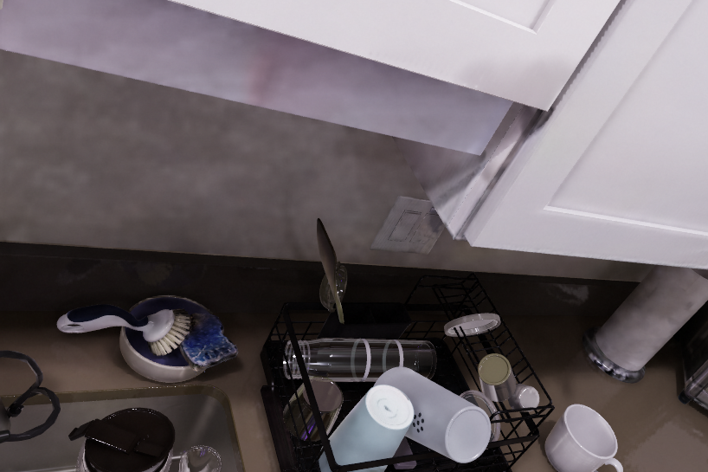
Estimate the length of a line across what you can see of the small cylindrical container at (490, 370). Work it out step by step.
Physical size ≈ 4.4 cm
Opposite edges: (480, 383), (512, 372)
Apparent size = √((512 − 480)² + (383 − 372)²) = 34 px
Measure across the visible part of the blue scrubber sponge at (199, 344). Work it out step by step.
Physical size ≈ 6.5 cm
Opposite edges: (181, 355), (224, 329)
Apparent size = √((224 − 181)² + (355 − 329)²) = 50 px
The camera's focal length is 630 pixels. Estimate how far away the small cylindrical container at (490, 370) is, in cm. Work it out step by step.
Depth = focal length × physical size ÷ apparent size = 630 × 4.4 ÷ 34 = 81.5 cm
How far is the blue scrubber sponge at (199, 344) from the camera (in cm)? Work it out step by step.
Depth = focal length × physical size ÷ apparent size = 630 × 6.5 ÷ 50 = 81.9 cm
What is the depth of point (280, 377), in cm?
88.0
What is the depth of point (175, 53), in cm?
41.1
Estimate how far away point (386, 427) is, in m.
0.766
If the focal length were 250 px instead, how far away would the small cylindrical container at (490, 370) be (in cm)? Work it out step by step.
Depth = focal length × physical size ÷ apparent size = 250 × 4.4 ÷ 34 = 32.4 cm
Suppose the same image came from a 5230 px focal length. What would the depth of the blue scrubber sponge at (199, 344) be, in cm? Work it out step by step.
Depth = focal length × physical size ÷ apparent size = 5230 × 6.5 ÷ 50 = 679.9 cm
